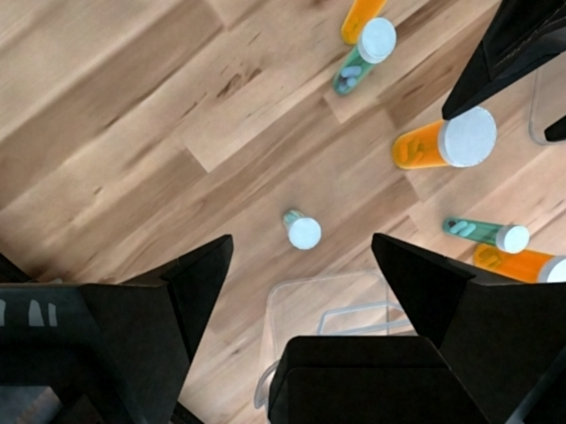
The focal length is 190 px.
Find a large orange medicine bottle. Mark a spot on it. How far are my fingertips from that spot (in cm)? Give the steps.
Where the fingertips would meet: at (302, 243), depth ≈ 11.0 cm
Large orange medicine bottle: at (408, 146), depth ≈ 18.6 cm
Forward = object depth − fingertip depth = 18.6 − 11.0 = 7.6 cm
Right of the fingertips ≈ 11.3 cm
Down from the fingertips ≈ -8.3 cm
Total distance = √(forward² + right² + down²) = √(7.6² + 11.3² + (-8.3)²) = 15.9 cm
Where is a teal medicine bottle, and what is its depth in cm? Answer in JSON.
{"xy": [472, 227], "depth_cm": 19.9}
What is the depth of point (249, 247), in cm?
20.9
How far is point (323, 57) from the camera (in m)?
0.191
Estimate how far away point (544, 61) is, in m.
0.079
